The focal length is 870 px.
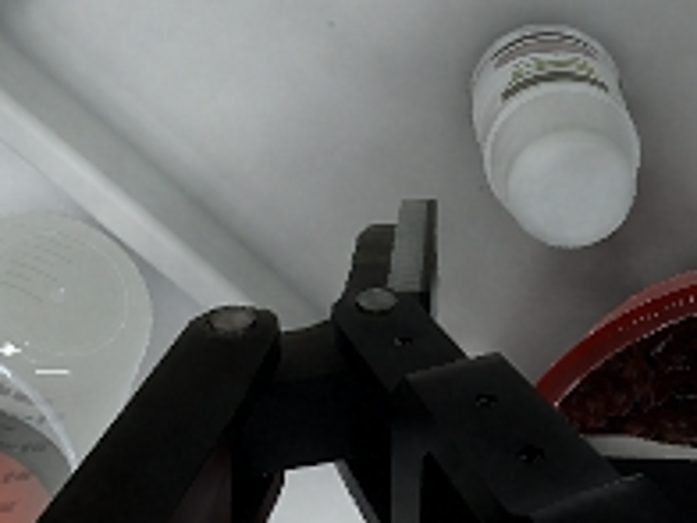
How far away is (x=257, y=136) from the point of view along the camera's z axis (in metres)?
0.27

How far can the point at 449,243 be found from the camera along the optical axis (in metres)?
0.28

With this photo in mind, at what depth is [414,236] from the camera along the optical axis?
0.14m

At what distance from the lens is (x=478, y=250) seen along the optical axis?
0.903 ft

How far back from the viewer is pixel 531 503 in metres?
0.08

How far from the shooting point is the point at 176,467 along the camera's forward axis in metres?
0.10

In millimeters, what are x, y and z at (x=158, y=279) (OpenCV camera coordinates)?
(-60, 3, 297)

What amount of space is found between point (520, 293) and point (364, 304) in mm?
171

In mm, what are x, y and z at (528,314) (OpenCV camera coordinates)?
(60, 16, 284)

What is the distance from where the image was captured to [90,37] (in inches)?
10.10

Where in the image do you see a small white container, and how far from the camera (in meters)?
(552, 168), 0.183 meters

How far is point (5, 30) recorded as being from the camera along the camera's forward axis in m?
0.25
